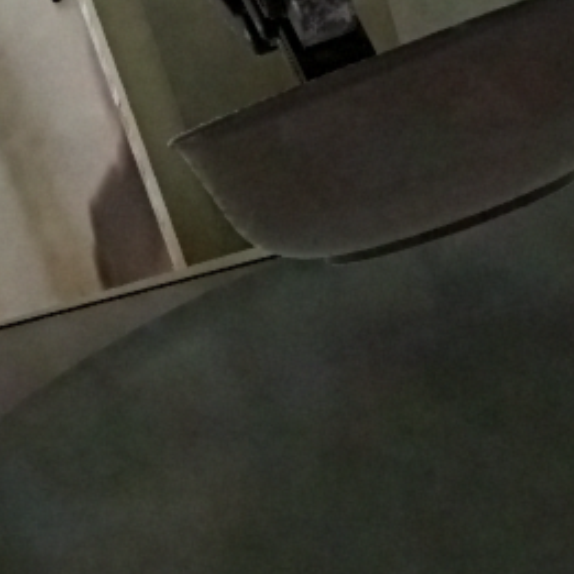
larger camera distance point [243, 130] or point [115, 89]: point [115, 89]
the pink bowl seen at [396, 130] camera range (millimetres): 237
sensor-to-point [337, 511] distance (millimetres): 240
